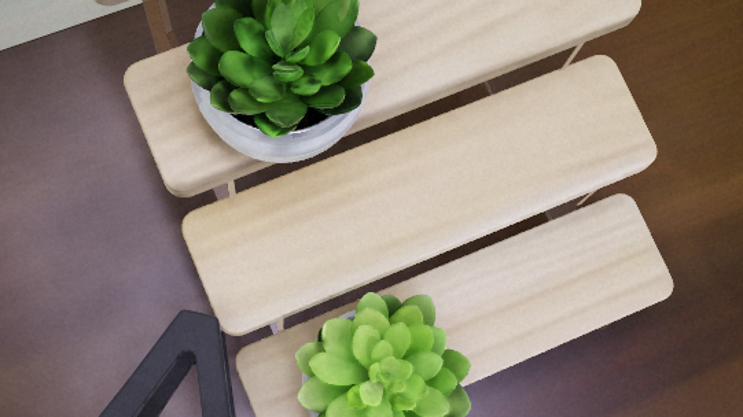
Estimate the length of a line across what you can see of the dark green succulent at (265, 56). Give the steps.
Real span ≈ 6.1 cm
Opposite edges: (195, 32), (367, 93)
Apparent span = √((367 - 195)² + (93 - 32)²) = 182 px
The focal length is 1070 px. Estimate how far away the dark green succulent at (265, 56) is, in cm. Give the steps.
Depth = focal length · real span / apparent span = 1070 · 6.1 / 182 = 35.9 cm
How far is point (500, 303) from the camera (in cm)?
48.3
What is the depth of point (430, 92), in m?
0.406
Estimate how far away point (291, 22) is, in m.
0.341
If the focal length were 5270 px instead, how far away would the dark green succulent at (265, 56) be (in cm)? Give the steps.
Depth = focal length · real span / apparent span = 5270 · 6.1 / 182 = 176.6 cm
